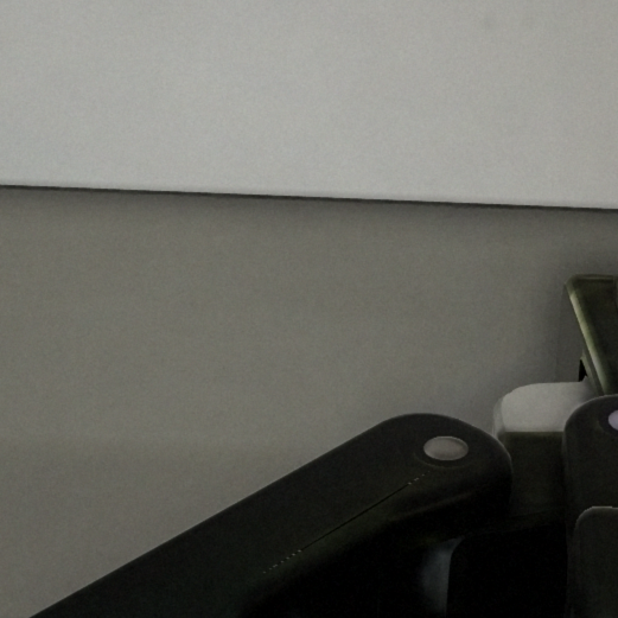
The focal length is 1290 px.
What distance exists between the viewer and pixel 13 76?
16.1 cm

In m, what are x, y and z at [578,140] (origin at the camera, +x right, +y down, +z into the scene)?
(0.034, -0.021, 0.160)

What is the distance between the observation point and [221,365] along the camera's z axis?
18.2cm

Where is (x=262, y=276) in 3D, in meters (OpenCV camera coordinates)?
(-0.006, -0.004, 0.177)

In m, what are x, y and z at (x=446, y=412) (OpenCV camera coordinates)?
(0.020, 0.015, 0.184)

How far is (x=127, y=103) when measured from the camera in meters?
0.16

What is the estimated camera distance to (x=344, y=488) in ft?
0.37

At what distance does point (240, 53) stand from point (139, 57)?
1.3 centimetres

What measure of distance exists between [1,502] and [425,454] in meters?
0.10

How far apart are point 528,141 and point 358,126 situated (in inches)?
0.84

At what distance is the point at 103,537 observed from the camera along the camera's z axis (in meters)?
0.20

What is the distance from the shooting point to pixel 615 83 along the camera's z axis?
0.16 m

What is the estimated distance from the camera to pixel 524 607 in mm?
122

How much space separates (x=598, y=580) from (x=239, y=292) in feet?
0.30

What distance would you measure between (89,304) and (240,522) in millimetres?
78

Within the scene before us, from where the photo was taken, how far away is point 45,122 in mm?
163

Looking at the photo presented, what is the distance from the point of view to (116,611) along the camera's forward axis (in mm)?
97
